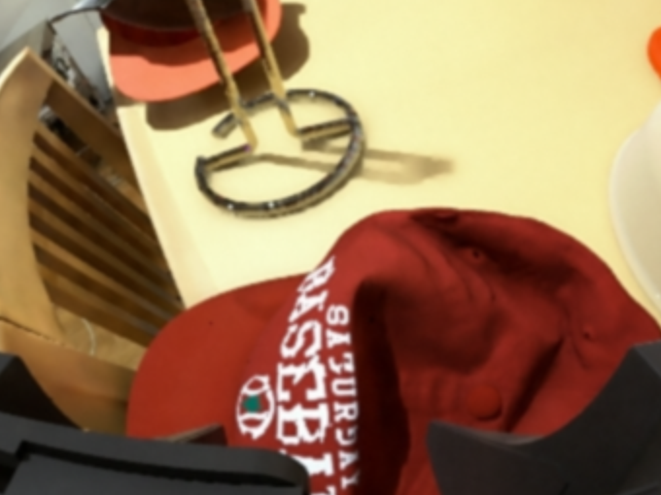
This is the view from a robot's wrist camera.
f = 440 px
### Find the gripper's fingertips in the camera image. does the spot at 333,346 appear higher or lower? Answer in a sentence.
The spot at 333,346 is higher in the camera image.

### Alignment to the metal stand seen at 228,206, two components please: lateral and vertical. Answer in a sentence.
Adjust 65mm to the left and 24mm up.

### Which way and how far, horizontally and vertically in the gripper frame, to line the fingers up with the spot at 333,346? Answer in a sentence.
It's 3mm to the right and 32mm up.

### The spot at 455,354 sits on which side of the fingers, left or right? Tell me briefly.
Should be right.

